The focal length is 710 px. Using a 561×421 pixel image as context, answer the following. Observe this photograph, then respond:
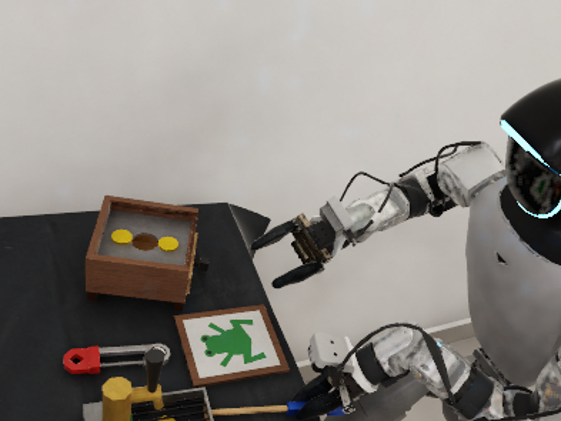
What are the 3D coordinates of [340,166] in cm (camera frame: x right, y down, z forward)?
(12.4, -9.0, 145.2)

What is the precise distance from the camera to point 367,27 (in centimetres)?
124.8

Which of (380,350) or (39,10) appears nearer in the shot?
(380,350)

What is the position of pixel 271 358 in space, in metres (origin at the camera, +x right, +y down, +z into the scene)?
(-0.012, 0.218, 1.034)

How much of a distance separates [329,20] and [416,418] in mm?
1178

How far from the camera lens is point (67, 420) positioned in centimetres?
91.2

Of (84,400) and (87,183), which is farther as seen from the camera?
(87,183)

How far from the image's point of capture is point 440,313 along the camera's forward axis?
202.8 cm

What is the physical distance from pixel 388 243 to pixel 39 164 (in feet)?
2.778

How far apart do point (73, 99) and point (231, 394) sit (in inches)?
20.14

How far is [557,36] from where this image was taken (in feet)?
4.765

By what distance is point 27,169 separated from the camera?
46.06 inches

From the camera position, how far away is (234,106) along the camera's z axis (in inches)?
49.13

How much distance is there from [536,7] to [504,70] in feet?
0.454

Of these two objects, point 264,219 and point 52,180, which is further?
point 264,219

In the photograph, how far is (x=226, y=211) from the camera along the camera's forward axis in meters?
1.282

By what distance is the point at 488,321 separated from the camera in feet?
3.156
